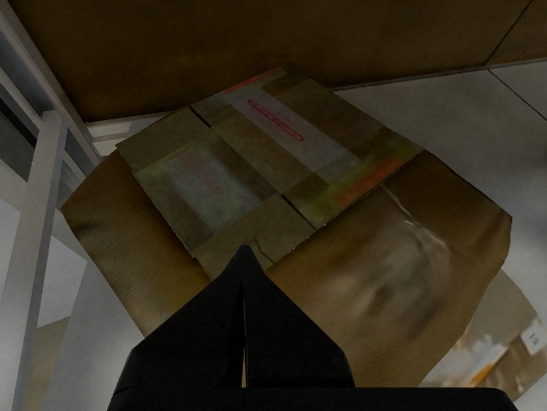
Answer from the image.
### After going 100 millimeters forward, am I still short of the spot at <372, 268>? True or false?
False.

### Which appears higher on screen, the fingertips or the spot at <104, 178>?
The spot at <104, 178>.

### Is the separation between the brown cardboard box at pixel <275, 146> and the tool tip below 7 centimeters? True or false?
False.

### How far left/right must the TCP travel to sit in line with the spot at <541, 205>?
Right by 37.3 centimeters.

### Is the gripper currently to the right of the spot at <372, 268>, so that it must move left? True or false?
False.

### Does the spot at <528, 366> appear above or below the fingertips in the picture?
Below.

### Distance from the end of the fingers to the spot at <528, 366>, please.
27.9 centimeters.

